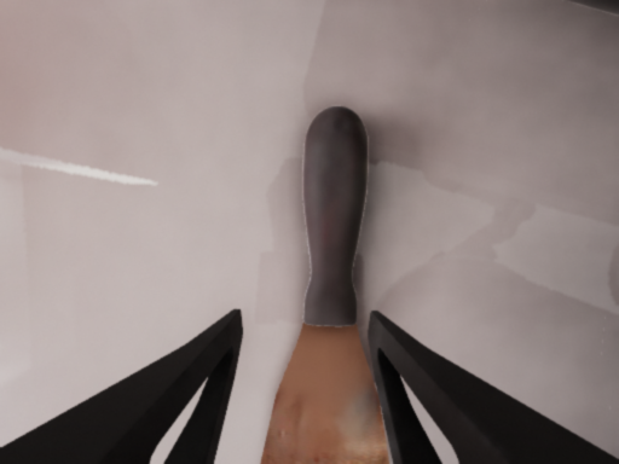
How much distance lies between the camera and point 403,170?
0.452ft

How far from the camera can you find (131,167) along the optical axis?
0.14m

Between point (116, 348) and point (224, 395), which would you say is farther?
point (116, 348)

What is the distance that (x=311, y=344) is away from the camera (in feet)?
0.45

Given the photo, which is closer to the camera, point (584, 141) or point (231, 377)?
point (231, 377)

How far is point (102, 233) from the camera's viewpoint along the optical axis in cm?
14.1

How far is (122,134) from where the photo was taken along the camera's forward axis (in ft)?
0.45

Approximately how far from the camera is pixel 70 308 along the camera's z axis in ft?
0.47

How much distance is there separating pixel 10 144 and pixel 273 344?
0.599 feet

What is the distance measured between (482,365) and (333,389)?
8.7 centimetres

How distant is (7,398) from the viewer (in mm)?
148

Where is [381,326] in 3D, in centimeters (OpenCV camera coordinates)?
(2.6, 3.5, 9.2)

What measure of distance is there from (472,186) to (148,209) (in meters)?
0.18

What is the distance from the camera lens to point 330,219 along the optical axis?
0.392 feet

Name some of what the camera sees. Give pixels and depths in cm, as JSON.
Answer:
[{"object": "scraper", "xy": [339, 423], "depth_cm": 14.4}]

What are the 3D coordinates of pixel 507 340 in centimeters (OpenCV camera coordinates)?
(11.2, 6.1, 14.3)

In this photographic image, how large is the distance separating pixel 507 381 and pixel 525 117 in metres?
0.15
